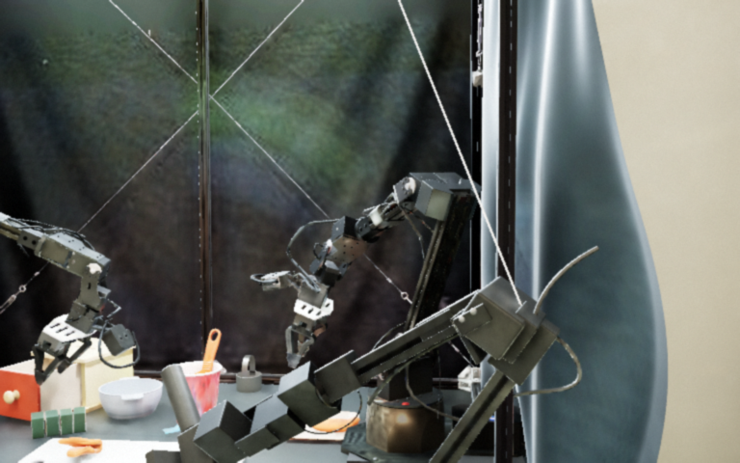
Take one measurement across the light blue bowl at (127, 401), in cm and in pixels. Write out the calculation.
True size ≈ 11.4 cm
Opposite edges: (99, 398), (160, 398)
Apparent size = 160 − 99 = 61 px
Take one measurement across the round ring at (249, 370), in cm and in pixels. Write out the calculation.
True size ≈ 8.0 cm
Opposite edges: (249, 354), (249, 392)
Apparent size = 392 − 354 = 38 px
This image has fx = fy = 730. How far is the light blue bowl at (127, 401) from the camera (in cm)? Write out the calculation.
Depth = focal length × true size / apparent size = 730 × 11.4 / 61 = 136.4 cm
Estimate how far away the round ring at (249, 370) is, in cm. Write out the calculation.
Depth = focal length × true size / apparent size = 730 × 8.0 / 38 = 153.7 cm
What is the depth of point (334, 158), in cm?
162.0
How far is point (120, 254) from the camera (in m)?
1.681
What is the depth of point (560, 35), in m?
0.748
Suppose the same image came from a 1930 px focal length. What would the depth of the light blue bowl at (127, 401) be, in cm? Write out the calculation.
Depth = focal length × true size / apparent size = 1930 × 11.4 / 61 = 360.7 cm
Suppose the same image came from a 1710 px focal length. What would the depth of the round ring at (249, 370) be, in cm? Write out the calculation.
Depth = focal length × true size / apparent size = 1710 × 8.0 / 38 = 360.0 cm
